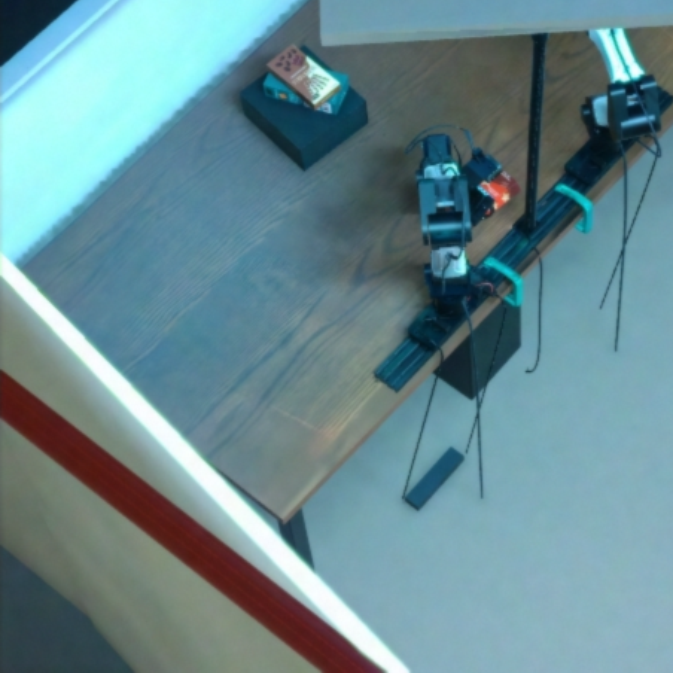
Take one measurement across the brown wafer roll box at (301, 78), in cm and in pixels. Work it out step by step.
Physical span: about 7.9 cm
Edge pixels: (291, 91), (315, 63)
Span in the image = sqrt((315 - 291)^2 + (91 - 63)^2) = 37 px
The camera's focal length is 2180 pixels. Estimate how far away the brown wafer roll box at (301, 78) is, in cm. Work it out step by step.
Distance = focal length * physical span / span in the image = 2180 * 7.9 / 37 = 465.5 cm
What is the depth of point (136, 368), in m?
4.385
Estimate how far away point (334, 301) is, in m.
4.437
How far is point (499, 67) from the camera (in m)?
4.708
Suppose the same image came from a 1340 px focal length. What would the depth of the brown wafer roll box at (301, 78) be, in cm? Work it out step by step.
Distance = focal length * physical span / span in the image = 1340 * 7.9 / 37 = 286.1 cm
